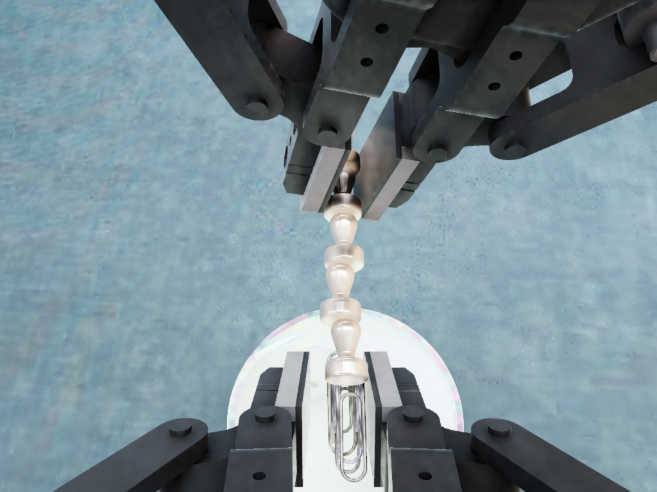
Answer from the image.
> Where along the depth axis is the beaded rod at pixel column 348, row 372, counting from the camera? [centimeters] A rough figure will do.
16 cm
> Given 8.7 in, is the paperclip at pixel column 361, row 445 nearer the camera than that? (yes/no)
yes
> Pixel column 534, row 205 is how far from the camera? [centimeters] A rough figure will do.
34 cm
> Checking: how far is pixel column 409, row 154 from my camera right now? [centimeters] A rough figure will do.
16 cm
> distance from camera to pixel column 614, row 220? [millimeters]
337 mm
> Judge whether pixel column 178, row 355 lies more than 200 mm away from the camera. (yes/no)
yes
